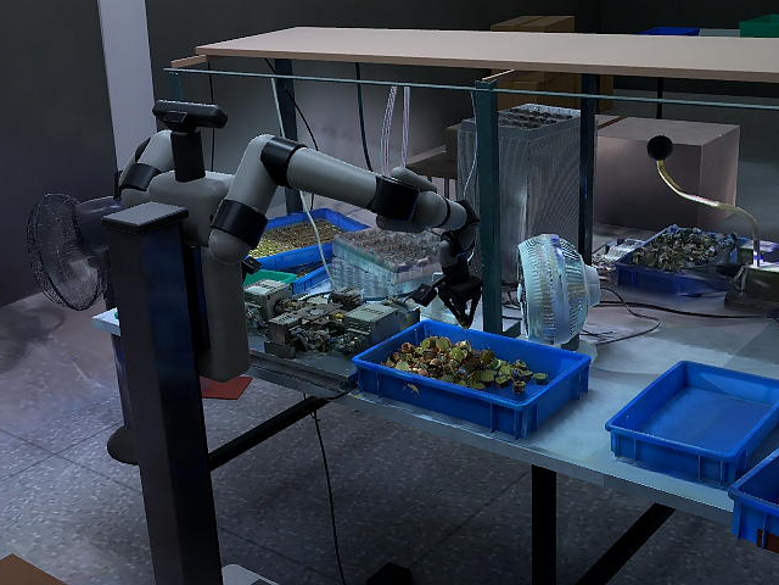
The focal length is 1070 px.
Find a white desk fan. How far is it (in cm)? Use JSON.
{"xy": [549, 302], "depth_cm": 232.8}
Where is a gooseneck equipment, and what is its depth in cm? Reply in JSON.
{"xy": [752, 285], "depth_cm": 266.4}
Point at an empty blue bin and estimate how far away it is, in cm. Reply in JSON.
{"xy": [685, 434], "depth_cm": 209.1}
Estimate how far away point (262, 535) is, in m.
3.185
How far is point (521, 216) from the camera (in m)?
2.854
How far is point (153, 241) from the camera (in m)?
1.994
